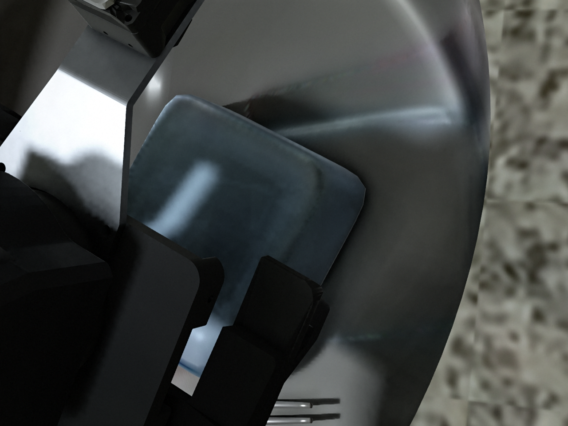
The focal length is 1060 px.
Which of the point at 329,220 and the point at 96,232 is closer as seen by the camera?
the point at 96,232

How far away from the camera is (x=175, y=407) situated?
30.7 cm

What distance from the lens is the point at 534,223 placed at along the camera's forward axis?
233mm

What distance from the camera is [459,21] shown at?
0.390 m

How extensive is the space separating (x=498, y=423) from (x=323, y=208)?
0.164 m

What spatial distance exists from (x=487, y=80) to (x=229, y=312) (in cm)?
12.4

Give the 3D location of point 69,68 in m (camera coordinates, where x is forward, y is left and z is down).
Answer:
(0.290, 0.059, -0.040)

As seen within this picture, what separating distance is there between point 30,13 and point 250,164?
15.6 cm

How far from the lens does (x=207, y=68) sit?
1.451 ft

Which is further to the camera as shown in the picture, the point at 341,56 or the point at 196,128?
the point at 341,56

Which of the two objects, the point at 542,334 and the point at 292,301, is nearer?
the point at 542,334

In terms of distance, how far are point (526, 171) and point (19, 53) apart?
302 mm

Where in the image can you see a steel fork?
[288,420]

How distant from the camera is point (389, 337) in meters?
0.392

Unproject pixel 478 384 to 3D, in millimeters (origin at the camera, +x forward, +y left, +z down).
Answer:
(230, -42, 37)

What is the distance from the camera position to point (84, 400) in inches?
11.68

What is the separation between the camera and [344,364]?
1.300 feet

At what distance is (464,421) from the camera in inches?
9.04
